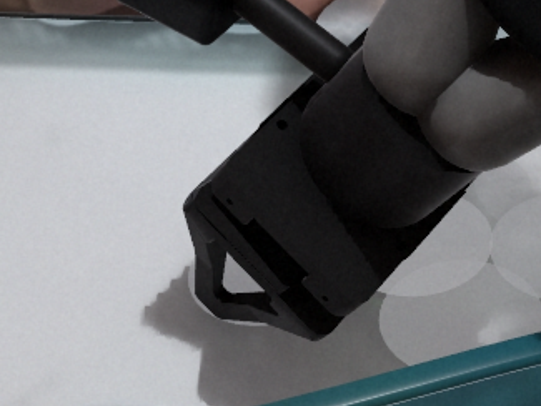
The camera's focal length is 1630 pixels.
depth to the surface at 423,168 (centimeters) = 51.0
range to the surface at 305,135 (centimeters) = 54.3
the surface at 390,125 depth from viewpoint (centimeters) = 50.8
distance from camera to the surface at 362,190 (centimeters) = 53.0
